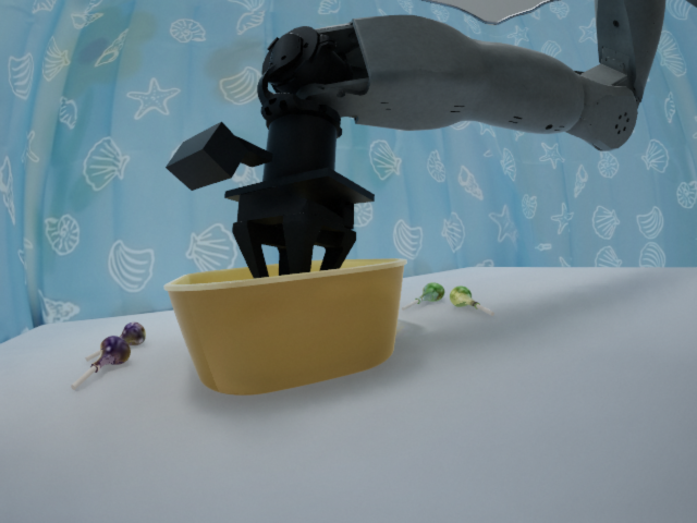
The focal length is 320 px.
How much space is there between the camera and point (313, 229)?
20.6 cm

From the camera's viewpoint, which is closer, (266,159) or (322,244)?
(266,159)

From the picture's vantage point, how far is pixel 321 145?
0.749 ft

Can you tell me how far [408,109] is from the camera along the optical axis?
26.9 cm

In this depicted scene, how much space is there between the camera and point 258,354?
0.532ft

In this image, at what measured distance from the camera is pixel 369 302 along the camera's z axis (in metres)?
0.186

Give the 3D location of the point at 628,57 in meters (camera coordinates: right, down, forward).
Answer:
(0.389, -0.283, 0.259)

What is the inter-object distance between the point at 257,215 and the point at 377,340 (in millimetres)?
120

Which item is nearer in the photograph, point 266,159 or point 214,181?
point 214,181

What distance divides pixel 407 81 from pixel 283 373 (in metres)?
0.232

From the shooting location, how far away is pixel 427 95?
25.0cm

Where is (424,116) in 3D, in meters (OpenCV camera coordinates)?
(0.073, -0.139, 0.282)

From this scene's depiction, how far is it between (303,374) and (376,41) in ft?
0.864

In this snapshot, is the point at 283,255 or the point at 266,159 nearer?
the point at 266,159

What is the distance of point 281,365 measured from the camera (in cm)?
16.9

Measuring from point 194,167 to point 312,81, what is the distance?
0.438 feet

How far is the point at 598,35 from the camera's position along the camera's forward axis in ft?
0.937
